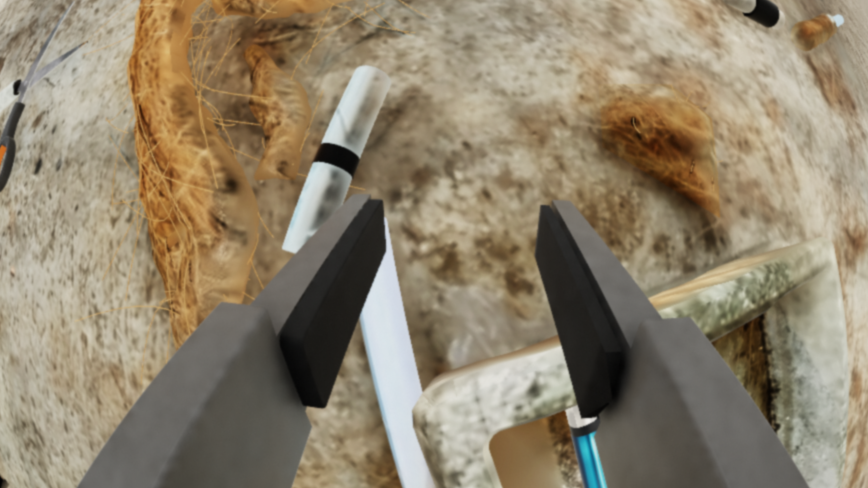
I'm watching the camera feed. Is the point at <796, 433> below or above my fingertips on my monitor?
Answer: below
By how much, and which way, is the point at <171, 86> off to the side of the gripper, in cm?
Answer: left by 12.0 centimetres
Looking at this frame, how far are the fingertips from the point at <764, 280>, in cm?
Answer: 12.0 centimetres
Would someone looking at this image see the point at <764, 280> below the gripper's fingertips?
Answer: yes
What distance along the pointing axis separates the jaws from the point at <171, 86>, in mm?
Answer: 52 millimetres
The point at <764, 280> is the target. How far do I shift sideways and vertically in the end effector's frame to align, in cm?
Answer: right by 11.4 centimetres, down by 3.0 centimetres
